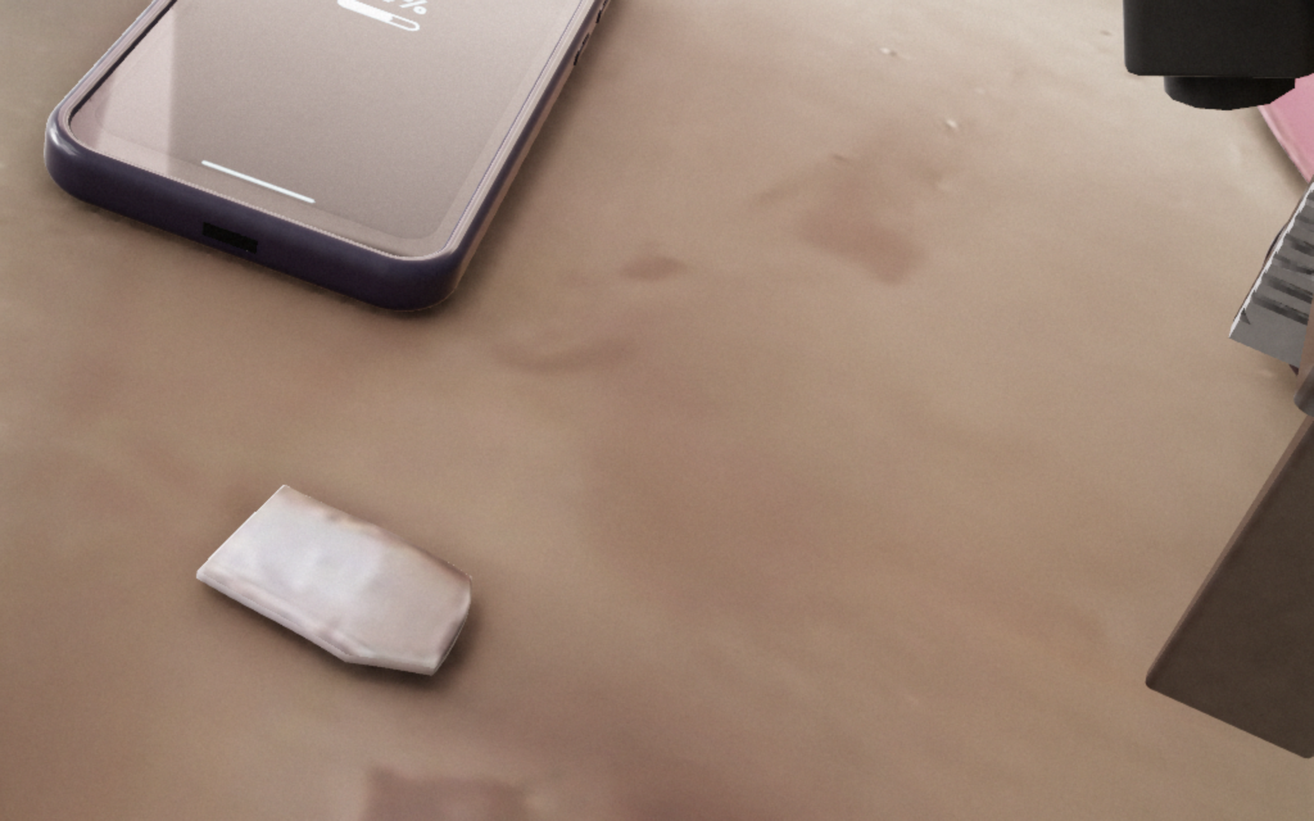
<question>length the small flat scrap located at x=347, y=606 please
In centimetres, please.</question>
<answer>Roughly 4.1 centimeters</answer>
